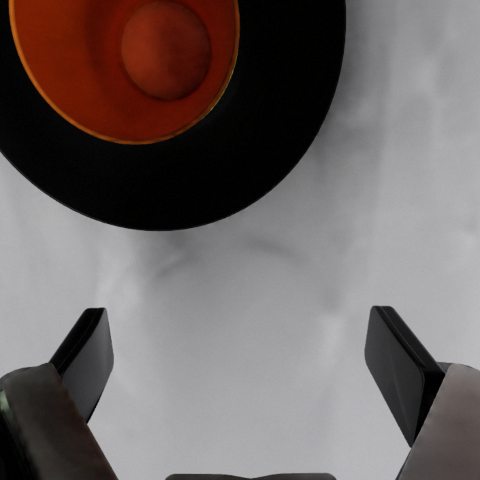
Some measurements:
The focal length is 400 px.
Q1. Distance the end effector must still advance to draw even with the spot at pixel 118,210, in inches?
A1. 3.2 inches.

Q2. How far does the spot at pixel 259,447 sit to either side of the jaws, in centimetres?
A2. Right 2.0 centimetres.

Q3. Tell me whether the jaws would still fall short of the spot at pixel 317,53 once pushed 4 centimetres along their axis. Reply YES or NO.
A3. YES.

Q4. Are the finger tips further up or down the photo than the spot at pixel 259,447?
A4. Up.

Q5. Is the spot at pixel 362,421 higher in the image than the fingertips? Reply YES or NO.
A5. NO.

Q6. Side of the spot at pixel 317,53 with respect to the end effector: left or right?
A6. Right.

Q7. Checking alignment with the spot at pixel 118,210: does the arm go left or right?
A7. Left.

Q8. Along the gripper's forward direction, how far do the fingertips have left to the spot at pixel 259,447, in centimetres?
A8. 13.8 centimetres.

